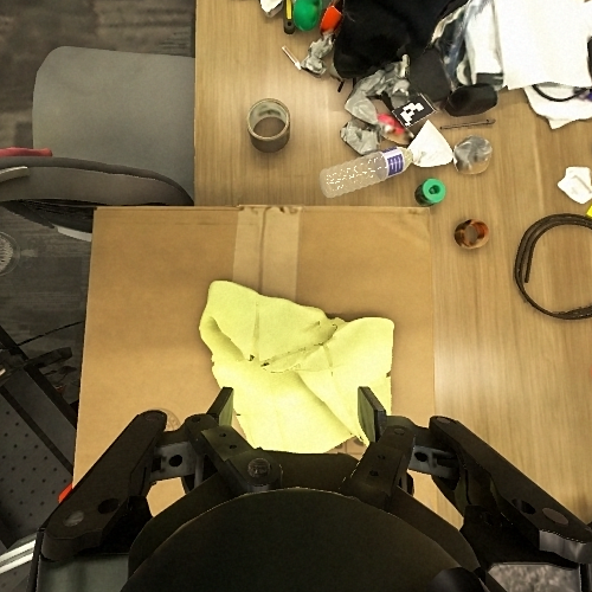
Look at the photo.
How much distance separates the camera from the point at (463, 95), in centimetres? Roughly is fine.
Answer: 48
What distance separates the point at (463, 95) from the white papers located at (554, 105), in centimetres? Roughly is fine.
Answer: 22
How much farther into the scene does the white papers located at (554, 105) lie than the point at (484, 566), in centimetres? Roughly is fine.
Answer: 44
How far away does the point at (570, 306) sit from the point where this was shot, in centimetres? Roughly is fine.
Answer: 54
The point at (589, 356) is less than 110 cm from camera, true?
Answer: Yes.
From the camera's point of view, is the point at (316, 175) more than 30 cm away?
Answer: Yes.
depth of the point at (548, 417)
I need it in centimetres. Roughly is fine.
Answer: 55
distance from the point at (570, 306) to the point at (484, 566), in centimetres? Roughly is fine.
Answer: 69
